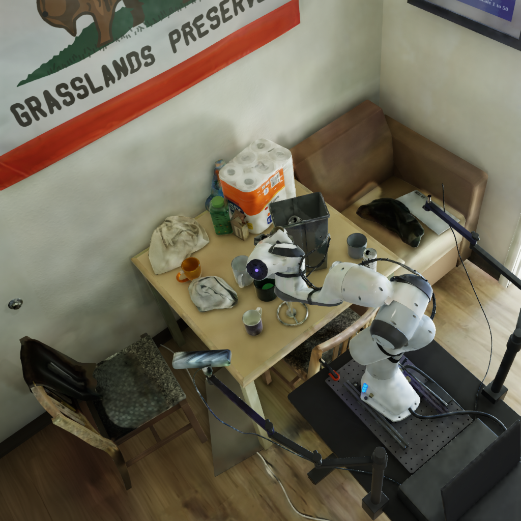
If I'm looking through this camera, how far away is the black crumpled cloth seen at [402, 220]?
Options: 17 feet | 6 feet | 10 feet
10 feet

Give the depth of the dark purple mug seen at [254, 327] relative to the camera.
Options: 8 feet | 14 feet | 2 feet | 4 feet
8 feet

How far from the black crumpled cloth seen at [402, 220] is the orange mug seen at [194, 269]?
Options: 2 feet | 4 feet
4 feet

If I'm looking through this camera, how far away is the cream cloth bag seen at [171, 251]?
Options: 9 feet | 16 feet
9 feet

